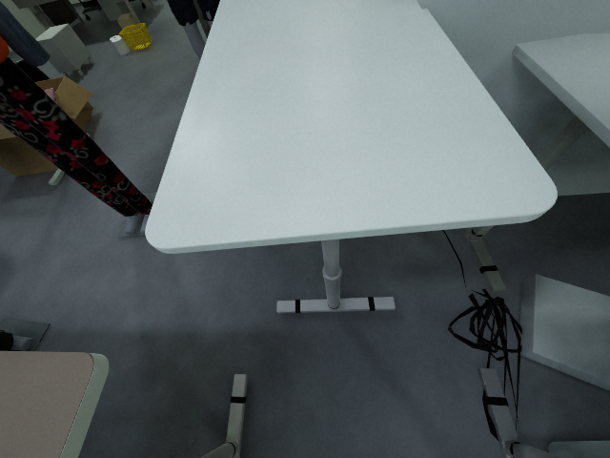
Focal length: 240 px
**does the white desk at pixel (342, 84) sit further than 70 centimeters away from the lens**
No

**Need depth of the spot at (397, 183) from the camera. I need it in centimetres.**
36.7 centimeters

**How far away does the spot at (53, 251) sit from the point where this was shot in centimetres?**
151.1 centimeters

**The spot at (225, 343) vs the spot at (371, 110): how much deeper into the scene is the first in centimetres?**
65.3 centimeters

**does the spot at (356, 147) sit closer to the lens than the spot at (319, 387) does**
Yes

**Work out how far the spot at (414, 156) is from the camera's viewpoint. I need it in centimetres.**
39.0 centimeters

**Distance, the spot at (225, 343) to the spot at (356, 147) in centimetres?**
107.0 centimeters

